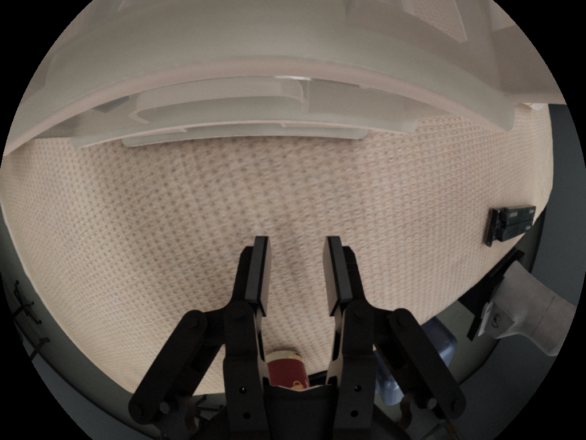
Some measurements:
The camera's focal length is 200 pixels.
<question>Camera-to-black folded laptop stand at (509, 226) range in metres?</question>
<answer>0.216</answer>
<question>I need to know which is nearer the camera, the point at (277, 216) or the point at (292, 357).</question>
<answer>point at (277, 216)</answer>
<question>depth from camera for the point at (284, 114)
[metres]</question>
<answer>0.084</answer>
<question>Camera-to-point at (282, 315) range in metres?</question>
<answer>0.207</answer>
<question>I need the actual distance from the point at (282, 315) to the black folded laptop stand at (509, 226), not the on-screen one. [metres]</question>
<answer>0.402</answer>
<question>From the camera, how far is the point at (400, 209) in metres?</question>
<answer>0.188</answer>
<question>Can you estimate how far the point at (277, 216) is from the point at (292, 357) in metres?</question>
<answer>0.175</answer>
<question>how far the point at (400, 209) from the point at (323, 200)
[metres]</question>
<answer>0.085</answer>
